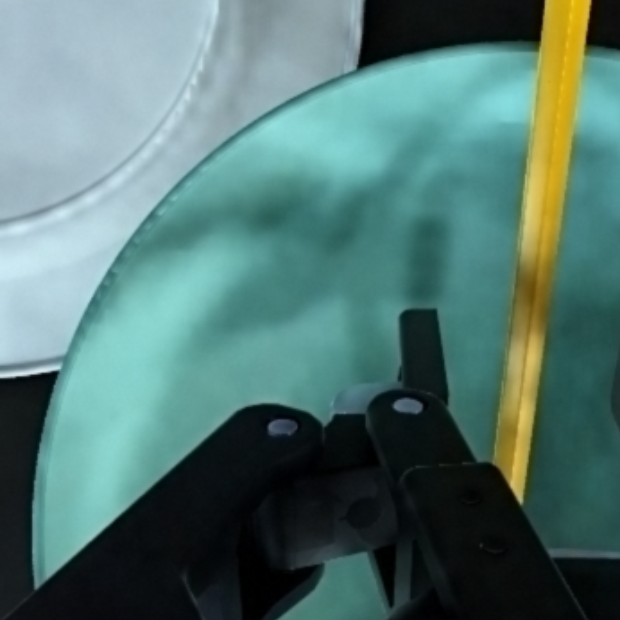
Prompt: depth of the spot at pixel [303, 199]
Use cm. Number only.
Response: 18.4

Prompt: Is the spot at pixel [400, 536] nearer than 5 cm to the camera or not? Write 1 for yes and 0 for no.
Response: 0

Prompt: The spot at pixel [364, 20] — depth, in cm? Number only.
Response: 22.5

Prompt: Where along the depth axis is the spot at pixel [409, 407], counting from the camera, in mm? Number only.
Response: 124

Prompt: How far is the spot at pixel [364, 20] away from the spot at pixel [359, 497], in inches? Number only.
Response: 5.6

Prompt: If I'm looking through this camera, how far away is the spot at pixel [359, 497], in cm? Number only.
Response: 12.4

